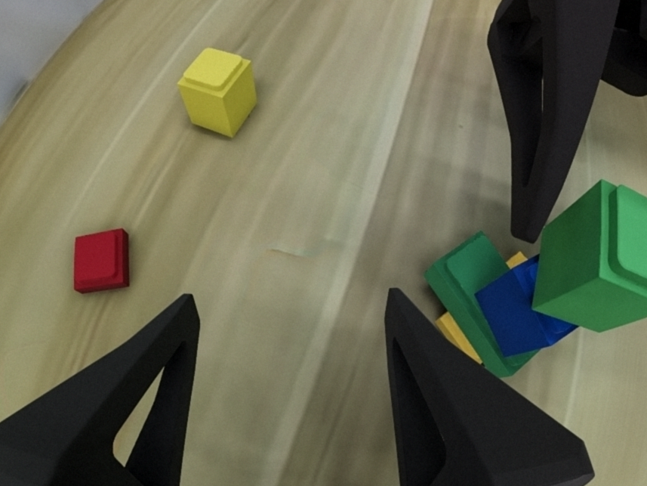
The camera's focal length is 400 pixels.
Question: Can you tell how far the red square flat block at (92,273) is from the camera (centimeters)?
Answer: 18.9 centimeters

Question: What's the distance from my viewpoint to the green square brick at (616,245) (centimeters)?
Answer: 8.6 centimeters

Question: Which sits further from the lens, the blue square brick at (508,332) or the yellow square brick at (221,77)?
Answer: The yellow square brick

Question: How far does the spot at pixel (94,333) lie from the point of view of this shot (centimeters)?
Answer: 19.1 centimeters

